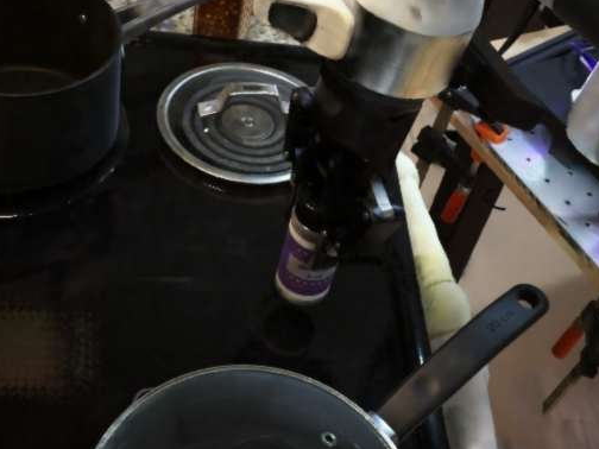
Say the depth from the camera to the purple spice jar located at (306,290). About 70.2 cm from the camera.
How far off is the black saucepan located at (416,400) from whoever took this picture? It's 60.2 cm away.
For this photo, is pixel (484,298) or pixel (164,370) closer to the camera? It's pixel (164,370).
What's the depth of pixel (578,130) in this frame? Its depth is about 112.1 cm.
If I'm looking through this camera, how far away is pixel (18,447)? Pixel (18,447) sits about 62.6 cm away.
